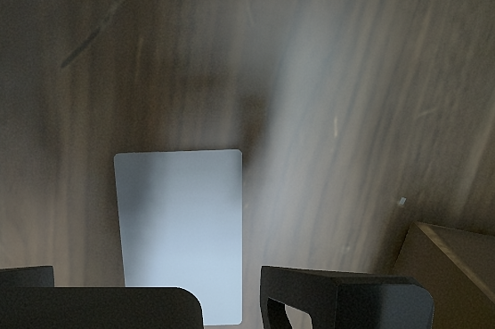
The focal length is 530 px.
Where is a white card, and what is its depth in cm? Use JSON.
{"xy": [180, 216], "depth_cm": 23.1}
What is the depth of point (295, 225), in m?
0.23
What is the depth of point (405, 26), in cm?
20.3
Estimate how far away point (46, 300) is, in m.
0.10
